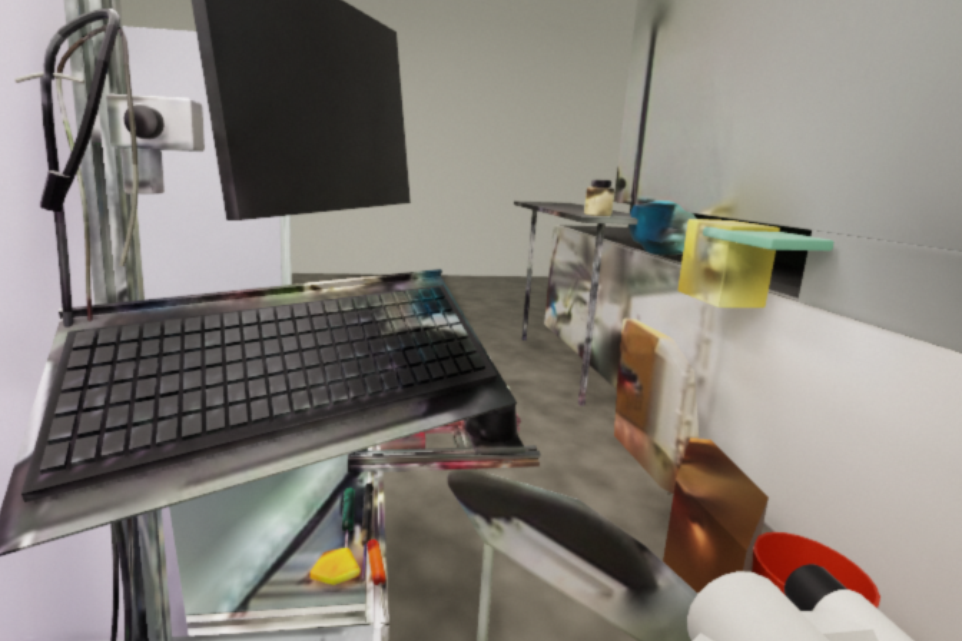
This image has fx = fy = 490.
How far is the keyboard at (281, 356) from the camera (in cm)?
39.7
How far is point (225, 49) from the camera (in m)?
0.41
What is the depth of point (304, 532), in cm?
75.8
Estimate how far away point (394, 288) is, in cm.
55.2
